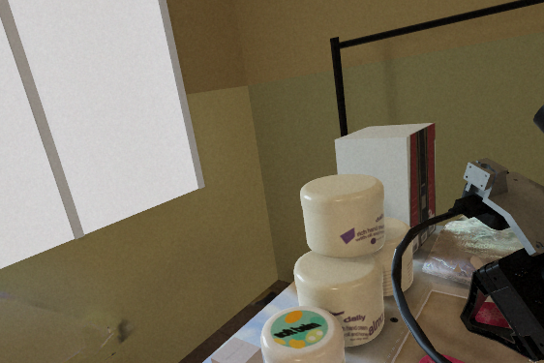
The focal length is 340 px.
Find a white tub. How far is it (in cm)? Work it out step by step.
Position in the image: (350, 213)
Edge pixels: (304, 217), (384, 215)
Size in pixels = sqrt((384 - 304)^2 + (217 - 215)^2) = 80 px
Actual size ≈ 8.4 cm
Depth = focal length * actual size / size in pixels = 340 * 8.4 / 80 = 35.7 cm
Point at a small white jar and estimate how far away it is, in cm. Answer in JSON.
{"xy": [317, 362], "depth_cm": 26.1}
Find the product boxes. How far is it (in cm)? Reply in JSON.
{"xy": [424, 174], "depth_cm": 48.7}
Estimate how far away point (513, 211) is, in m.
0.25
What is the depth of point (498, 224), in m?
0.27
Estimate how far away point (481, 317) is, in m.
0.31
